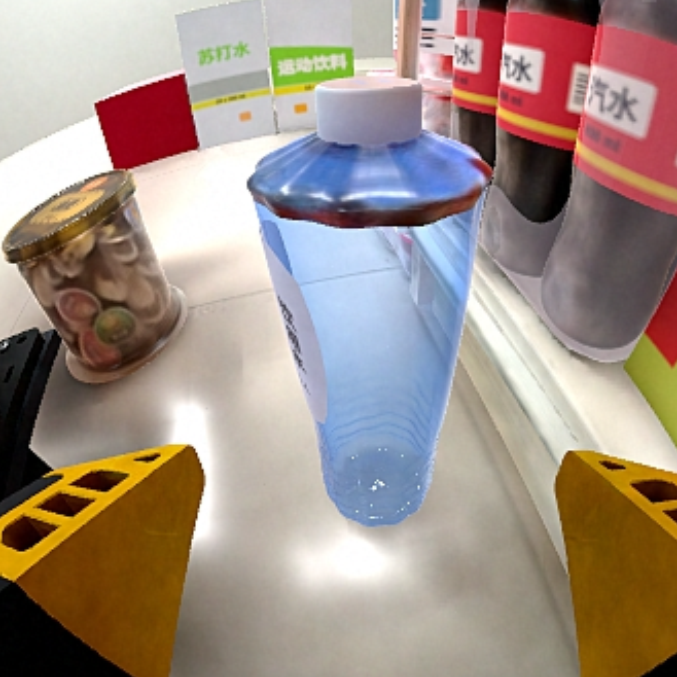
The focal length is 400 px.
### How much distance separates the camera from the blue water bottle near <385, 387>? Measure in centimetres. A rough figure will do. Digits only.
15

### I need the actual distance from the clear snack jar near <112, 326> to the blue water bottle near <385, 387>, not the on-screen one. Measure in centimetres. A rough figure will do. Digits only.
33

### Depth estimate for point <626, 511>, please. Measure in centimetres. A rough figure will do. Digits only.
6

